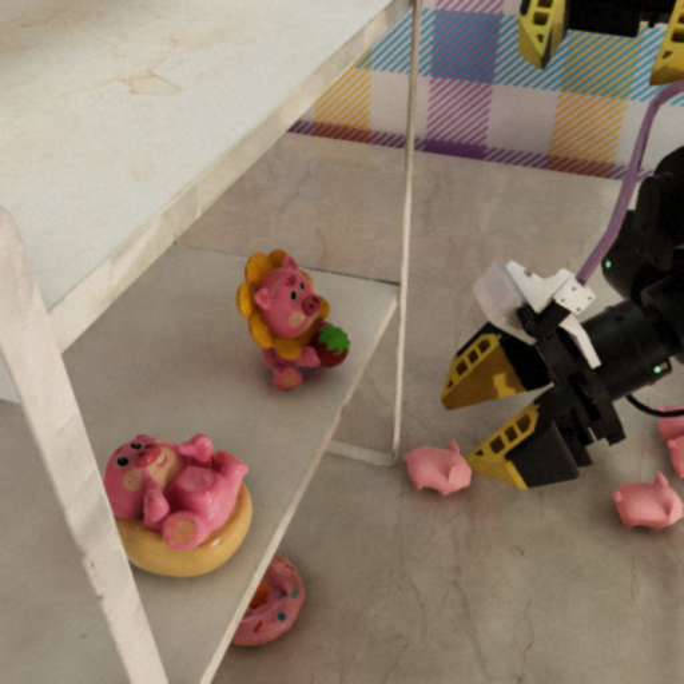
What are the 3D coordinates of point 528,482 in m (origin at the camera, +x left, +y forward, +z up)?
(-0.121, 0.472, -0.091)

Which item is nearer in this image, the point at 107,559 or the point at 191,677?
the point at 107,559

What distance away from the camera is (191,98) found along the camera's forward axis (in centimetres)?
22.4

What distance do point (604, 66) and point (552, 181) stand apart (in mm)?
162

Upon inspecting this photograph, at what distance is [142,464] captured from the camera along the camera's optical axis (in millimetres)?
283

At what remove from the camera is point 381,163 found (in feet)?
3.13

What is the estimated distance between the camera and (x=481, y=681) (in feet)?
1.37

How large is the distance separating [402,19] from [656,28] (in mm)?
318

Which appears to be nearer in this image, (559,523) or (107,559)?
(107,559)

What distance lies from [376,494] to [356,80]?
71.2 cm

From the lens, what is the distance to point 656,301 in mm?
462

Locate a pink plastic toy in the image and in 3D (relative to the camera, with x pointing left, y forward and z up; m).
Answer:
(430, 468), at (-0.063, 0.514, -0.089)

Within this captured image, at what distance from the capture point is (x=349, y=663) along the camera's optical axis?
42.7 cm

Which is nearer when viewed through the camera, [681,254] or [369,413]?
[681,254]

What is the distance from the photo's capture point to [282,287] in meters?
0.35

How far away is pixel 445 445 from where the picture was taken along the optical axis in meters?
0.56

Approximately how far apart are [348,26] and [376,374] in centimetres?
37.7

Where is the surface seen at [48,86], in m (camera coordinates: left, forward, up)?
(0.094, 0.233, 0.082)
